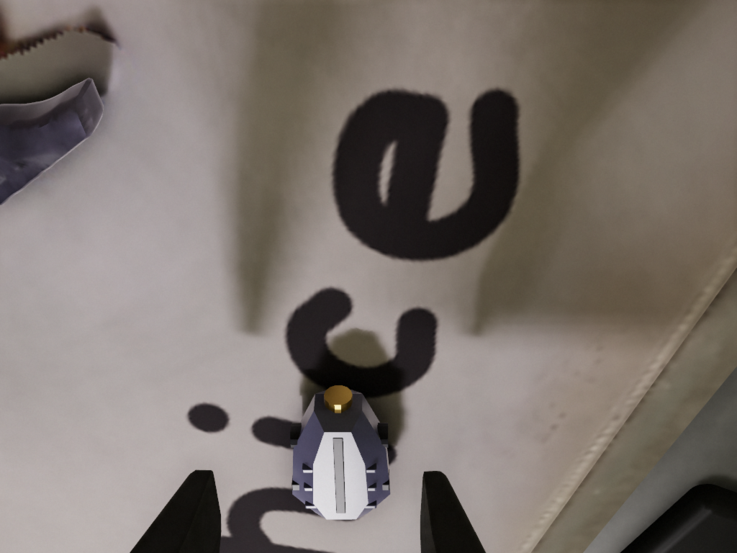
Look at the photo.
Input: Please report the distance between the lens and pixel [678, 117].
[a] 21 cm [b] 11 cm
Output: [b]
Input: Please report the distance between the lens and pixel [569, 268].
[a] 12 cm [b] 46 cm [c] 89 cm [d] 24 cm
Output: [a]
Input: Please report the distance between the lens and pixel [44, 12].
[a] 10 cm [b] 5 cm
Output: [a]
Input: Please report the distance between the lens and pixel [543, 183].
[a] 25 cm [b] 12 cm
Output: [b]
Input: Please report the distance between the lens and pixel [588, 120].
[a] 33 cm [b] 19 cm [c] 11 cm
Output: [c]
